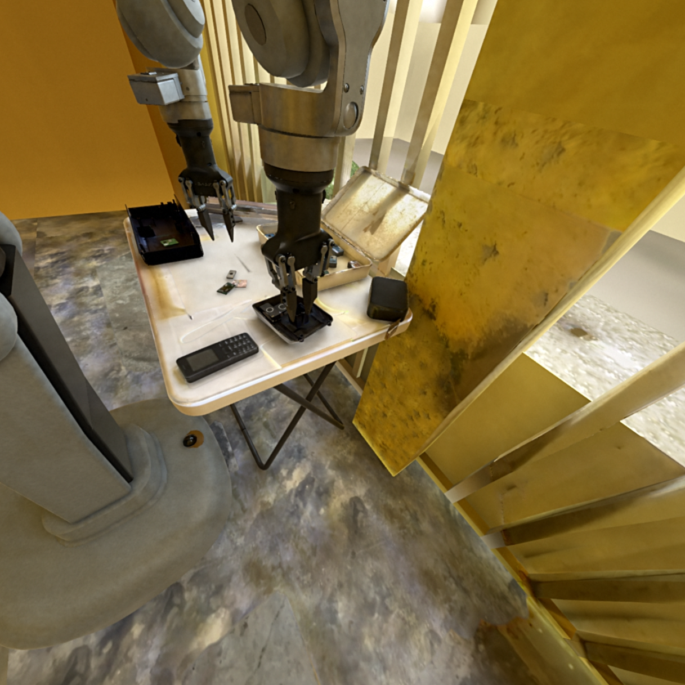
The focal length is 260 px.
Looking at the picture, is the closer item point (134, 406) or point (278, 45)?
point (278, 45)

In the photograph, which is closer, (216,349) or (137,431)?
(216,349)

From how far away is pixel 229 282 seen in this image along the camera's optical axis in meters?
0.568

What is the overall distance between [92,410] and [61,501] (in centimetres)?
19.6

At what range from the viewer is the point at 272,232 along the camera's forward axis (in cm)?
74.8

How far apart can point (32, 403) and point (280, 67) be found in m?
0.529

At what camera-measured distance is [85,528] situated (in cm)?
57.7

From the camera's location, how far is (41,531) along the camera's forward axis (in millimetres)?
603

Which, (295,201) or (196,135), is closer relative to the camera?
(295,201)

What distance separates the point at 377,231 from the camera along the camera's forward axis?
27.12 inches

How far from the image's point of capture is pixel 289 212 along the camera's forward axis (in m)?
0.273

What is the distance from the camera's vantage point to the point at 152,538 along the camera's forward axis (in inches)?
24.57

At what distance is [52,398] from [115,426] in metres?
0.332

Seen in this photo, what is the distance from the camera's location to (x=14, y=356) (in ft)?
1.048

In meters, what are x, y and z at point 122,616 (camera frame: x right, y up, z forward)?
(-0.563, -0.701, 0.629)

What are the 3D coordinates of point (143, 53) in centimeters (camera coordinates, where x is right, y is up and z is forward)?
(-27.6, 39.9, 36.3)

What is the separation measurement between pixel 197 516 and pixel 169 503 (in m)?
0.083
